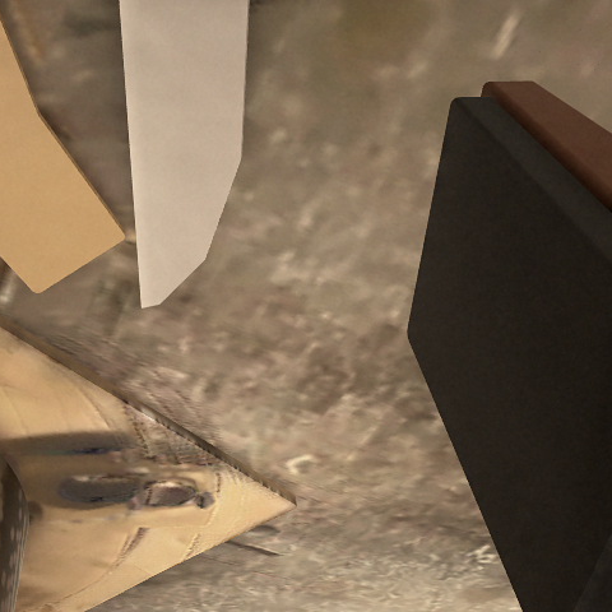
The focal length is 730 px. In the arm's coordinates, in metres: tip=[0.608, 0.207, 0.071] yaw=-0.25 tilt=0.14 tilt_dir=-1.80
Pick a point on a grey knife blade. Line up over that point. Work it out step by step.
Grey knife blade: at (204, 111)
Where the gripper would land: (184, 19)
Error right in the image ~ 0.003 m
Error up in the image ~ -0.015 m
Image right, in the arm's axes = (cos(yaw), sin(yaw)) = (cos(-0.25), sin(-0.25)) = (0.969, -0.247)
Image up, in the arm's axes = (-sin(yaw), cos(yaw)) = (0.247, 0.969)
Move = error right * image right + error up * image up = 0.003 * (0.969, -0.247) + (-0.015) * (0.247, 0.969) = (-0.001, -0.015) m
Goal = tip + move = (0.608, 0.207) + (-0.001, -0.015) = (0.607, 0.192) m
Length of the move = sqrt((-0.001)**2 + (-0.015)**2) = 0.015 m
Lined up before moving (within 0.02 m)? 0.015 < 0.02, so yes
